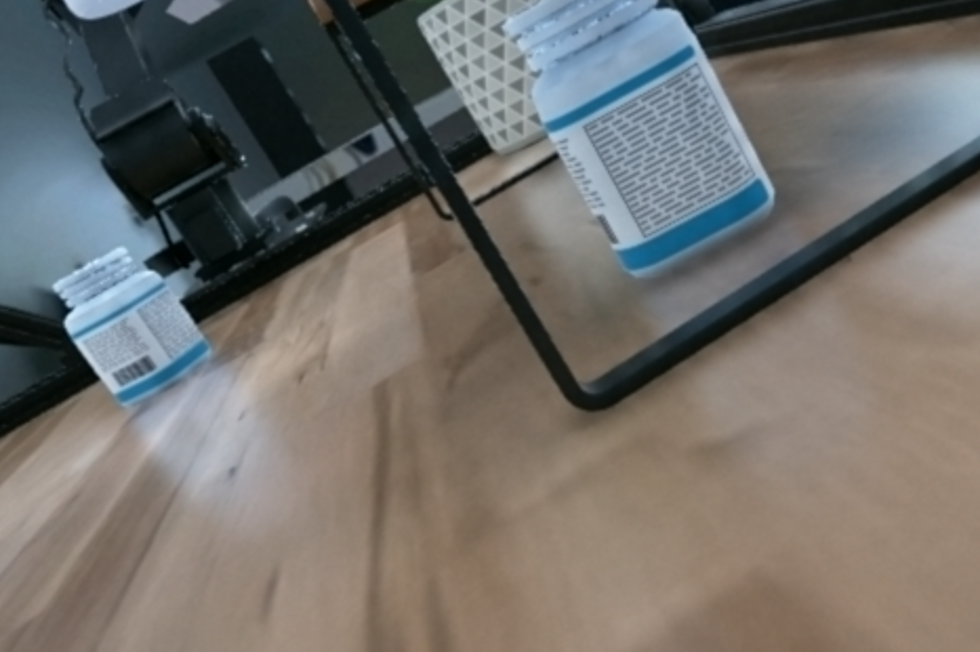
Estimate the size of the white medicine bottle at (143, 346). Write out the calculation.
Physical span: about 6.5 cm
Opposite edges: (104, 290), (172, 386)
Span in pixels = sqrt((172 - 104)^2 + (386 - 290)^2) = 118 px
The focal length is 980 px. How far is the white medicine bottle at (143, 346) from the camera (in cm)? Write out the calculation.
Depth = focal length * physical span / span in pixels = 980 * 6.5 / 118 = 54.0 cm
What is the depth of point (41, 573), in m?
0.330
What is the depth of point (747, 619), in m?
0.126
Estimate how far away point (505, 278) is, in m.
0.200
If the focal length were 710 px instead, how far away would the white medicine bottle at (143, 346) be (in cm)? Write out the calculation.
Depth = focal length * physical span / span in pixels = 710 * 6.5 / 118 = 39.1 cm
